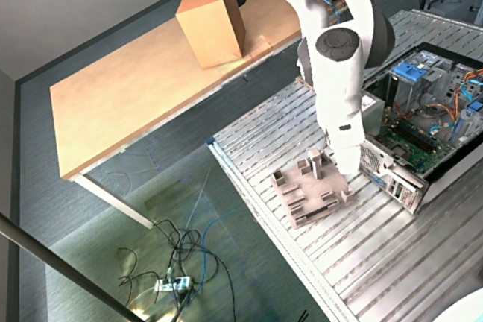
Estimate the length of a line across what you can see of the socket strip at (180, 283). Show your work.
Actual size ≈ 21.9 cm
Edge pixels: (159, 285), (192, 283)
Apparent size = √((192 - 159)² + (285 - 283)²) = 33 px
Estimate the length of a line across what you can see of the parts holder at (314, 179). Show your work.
Actual size ≈ 20.5 cm
Edge pixels: (300, 159), (326, 215)
Apparent size = √((326 - 300)² + (215 - 159)²) = 62 px
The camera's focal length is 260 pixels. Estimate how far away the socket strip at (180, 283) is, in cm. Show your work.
Distance = focal length × actual size / apparent size = 260 × 21.9 / 33 = 172.5 cm
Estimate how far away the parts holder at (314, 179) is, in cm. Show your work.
Distance = focal length × actual size / apparent size = 260 × 20.5 / 62 = 86.0 cm
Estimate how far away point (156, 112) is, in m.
1.46
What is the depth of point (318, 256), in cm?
73.6
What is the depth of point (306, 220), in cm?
79.1
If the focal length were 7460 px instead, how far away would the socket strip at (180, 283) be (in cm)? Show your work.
Distance = focal length × actual size / apparent size = 7460 × 21.9 / 33 = 4950.7 cm
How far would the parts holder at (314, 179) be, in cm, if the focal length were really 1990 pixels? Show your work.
Distance = focal length × actual size / apparent size = 1990 × 20.5 / 62 = 658.0 cm
